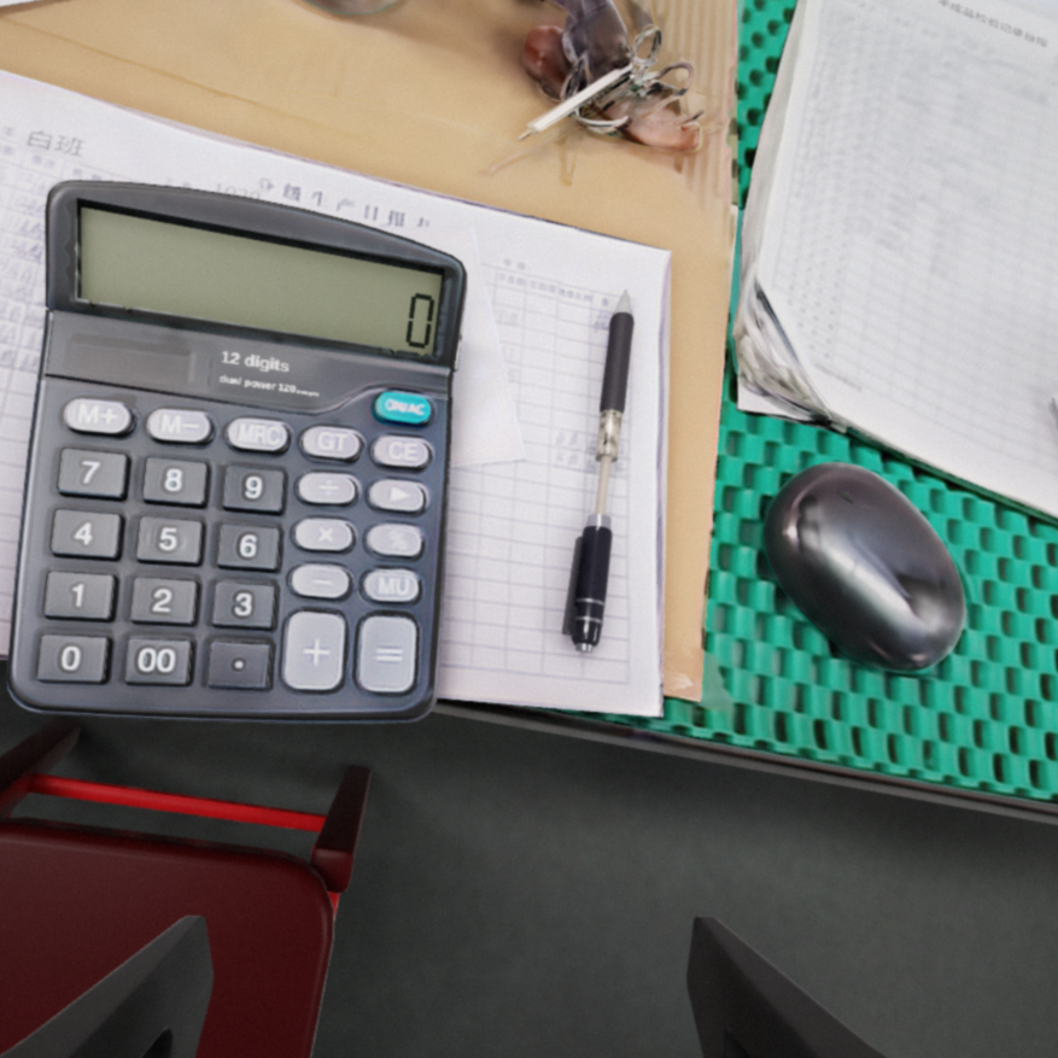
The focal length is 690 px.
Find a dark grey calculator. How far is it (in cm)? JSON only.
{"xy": [218, 508], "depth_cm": 20.1}
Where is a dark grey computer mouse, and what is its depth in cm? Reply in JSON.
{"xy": [876, 605], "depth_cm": 26.8}
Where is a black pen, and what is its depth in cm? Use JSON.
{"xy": [595, 536], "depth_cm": 24.3}
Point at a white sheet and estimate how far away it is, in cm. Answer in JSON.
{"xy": [777, 411], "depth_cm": 30.4}
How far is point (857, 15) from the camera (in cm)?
36.7
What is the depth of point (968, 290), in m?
0.343
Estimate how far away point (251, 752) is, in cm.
92.5
